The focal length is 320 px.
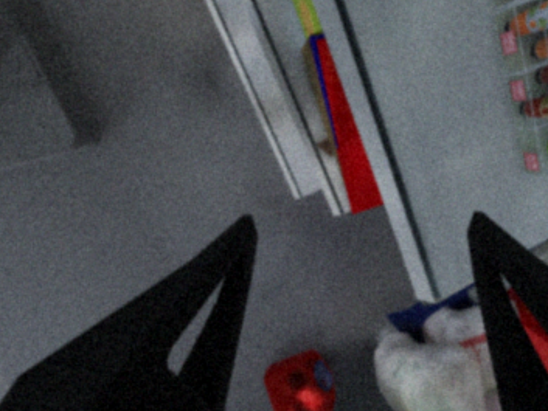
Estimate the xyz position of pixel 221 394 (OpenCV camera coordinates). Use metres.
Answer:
(-0.011, 0.062, 0.120)

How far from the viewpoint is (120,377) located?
0.077 meters

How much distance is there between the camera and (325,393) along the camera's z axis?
4.795 feet

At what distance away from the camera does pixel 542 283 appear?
66 millimetres

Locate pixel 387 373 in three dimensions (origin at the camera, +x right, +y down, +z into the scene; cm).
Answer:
(54.7, 73.9, 136.8)

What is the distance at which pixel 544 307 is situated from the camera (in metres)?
0.064

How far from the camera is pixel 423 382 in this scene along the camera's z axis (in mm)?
1272

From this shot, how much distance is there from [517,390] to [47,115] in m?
1.172

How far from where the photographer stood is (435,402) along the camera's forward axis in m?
1.232

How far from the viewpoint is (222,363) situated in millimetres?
120

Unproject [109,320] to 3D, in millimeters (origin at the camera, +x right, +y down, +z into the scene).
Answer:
(-33, 26, 91)

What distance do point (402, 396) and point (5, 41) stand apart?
68.84 inches

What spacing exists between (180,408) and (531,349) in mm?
106

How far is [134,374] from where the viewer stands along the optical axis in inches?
3.16

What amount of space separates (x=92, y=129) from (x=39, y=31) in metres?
0.276

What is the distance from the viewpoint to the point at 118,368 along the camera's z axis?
7.7 cm
